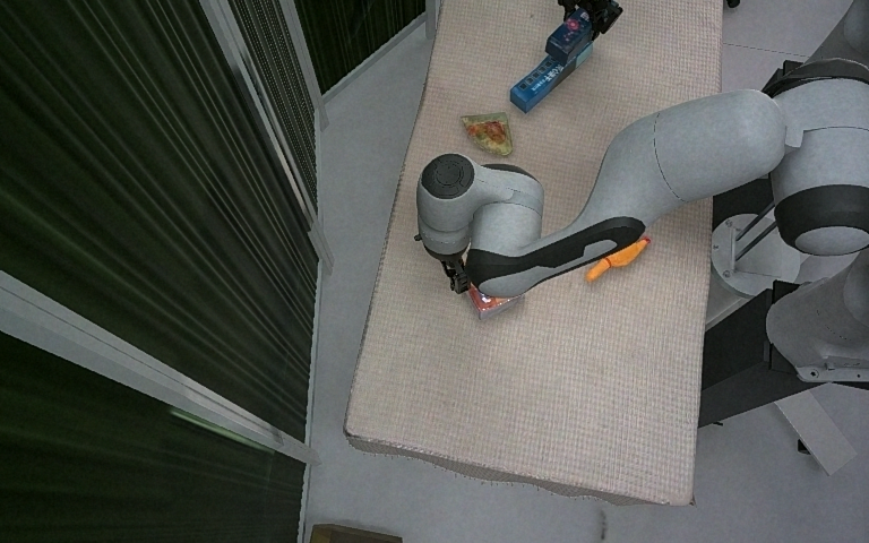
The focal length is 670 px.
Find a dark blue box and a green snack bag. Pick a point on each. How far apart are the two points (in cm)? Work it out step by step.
Dark blue box: pixel (567, 49), depth ≈ 129.3 cm
Green snack bag: pixel (481, 128), depth ≈ 134.6 cm
Difference across the image ≈ 21.4 cm
Depth difference = 134.6 − 129.3 = 5.3 cm
Total distance = √(difference across the image² + depth difference²) = √(21.4² + 5.3²) = 22.0 cm
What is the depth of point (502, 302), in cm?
119.9
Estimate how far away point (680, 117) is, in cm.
71.7
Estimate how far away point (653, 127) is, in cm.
73.8
